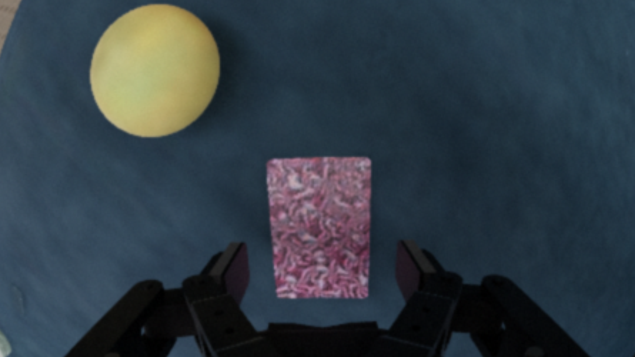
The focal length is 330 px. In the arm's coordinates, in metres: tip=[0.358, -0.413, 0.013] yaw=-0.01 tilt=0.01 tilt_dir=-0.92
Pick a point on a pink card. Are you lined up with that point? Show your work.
Pink card: pixel (300, 192)
Where the gripper would land: (321, 236)
Error right in the picture: about -0.011 m
Error up in the picture: about 0.026 m
Picture right, in the arm's axes = (cos(yaw), sin(yaw)) = (cos(-0.01), sin(-0.01)) = (1.000, -0.010)
Picture up, in the arm's axes = (-sin(yaw), cos(yaw)) = (0.010, 1.000)
Move = error right * picture right + error up * picture up = -0.011 * (1.000, -0.010) + 0.026 * (0.010, 1.000) = (-0.011, 0.026) m
New position = tip + move = (0.358, -0.413) + (-0.011, 0.026) = (0.347, -0.387) m
Length of the move = sqrt((-0.011)^2 + 0.026^2) = 0.028 m
Lined up (within 0.02 m)? 0.028 >= 0.02, so no
